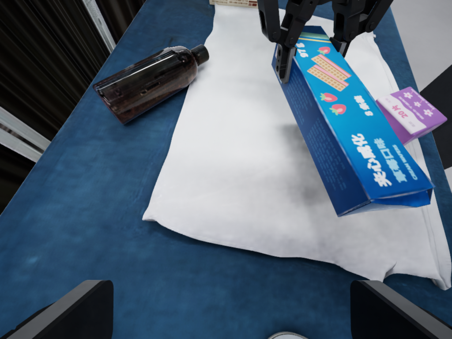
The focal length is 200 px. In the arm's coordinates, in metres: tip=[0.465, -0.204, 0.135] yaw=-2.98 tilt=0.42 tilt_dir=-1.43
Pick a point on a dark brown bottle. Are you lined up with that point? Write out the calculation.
Dark brown bottle: pixel (140, 87)
Going straight down, the gripper lands at: (225, 274)
Gap right in the picture ≈ -0.127 m
Gap up in the picture ≈ 0.245 m
Picture right, in the arm's axes = (cos(yaw), sin(yaw)) = (cos(-2.98), sin(-2.98)) = (-0.987, -0.161)
Picture up, in the arm's axes = (-sin(yaw), cos(yaw)) = (0.161, -0.987)
Move = gap right * picture right + gap up * picture up = -0.127 * (-0.987, -0.161) + 0.245 * (0.161, -0.987) = (0.165, -0.221) m
New position = tip + move = (0.465, -0.204) + (0.165, -0.221) = (0.630, -0.425) m
Length of the move = sqrt(0.165^2 + (-0.221)^2) = 0.276 m
Lined up (within 0.02 m)? 0.276 >= 0.02, so no
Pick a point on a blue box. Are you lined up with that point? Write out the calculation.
Blue box: pixel (377, 170)
Going straight down, the gripper lands at: (225, 274)
Gap right in the picture ≈ 0.109 m
Gap up in the picture ≈ 0.074 m
Picture right, in the arm's axes = (cos(yaw), sin(yaw)) = (cos(-2.98), sin(-2.98)) = (-0.987, -0.161)
Picture up, in the arm's axes = (-sin(yaw), cos(yaw)) = (0.161, -0.987)
Move = gap right * picture right + gap up * picture up = 0.109 * (-0.987, -0.161) + 0.074 * (0.161, -0.987) = (-0.096, -0.091) m
New position = tip + move = (0.465, -0.204) + (-0.096, -0.091) = (0.369, -0.295) m
Length of the move = sqrt((-0.096)^2 + (-0.091)^2) = 0.132 m
Lined up (within 0.02 m)? 0.132 >= 0.02, so no
